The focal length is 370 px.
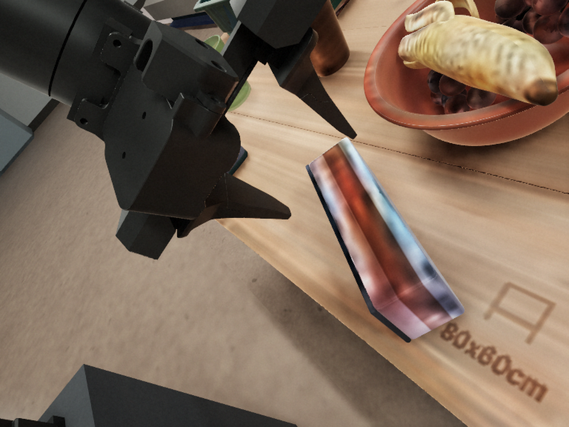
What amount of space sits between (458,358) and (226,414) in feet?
1.507

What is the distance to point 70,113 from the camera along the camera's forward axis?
17.2 centimetres

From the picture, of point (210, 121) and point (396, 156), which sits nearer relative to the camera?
point (210, 121)

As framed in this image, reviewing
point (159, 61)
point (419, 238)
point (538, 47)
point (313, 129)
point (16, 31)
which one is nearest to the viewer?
point (159, 61)

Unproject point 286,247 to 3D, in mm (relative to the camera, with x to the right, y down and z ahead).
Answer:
(2, 31, 335)

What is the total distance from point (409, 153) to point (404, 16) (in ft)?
0.358

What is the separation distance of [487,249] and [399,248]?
6.7cm

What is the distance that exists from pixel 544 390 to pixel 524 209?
10.3 centimetres

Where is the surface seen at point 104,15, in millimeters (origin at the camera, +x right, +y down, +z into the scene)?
(-78, -86, 162)

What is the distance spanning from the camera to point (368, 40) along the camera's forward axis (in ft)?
1.434

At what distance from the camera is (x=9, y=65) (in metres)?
0.159

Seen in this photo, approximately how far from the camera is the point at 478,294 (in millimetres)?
219

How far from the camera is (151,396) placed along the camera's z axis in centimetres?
47.3

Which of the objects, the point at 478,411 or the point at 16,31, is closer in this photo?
the point at 16,31

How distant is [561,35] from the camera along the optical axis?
0.214 metres

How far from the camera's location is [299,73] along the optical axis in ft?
0.604

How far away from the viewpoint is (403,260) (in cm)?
19.9
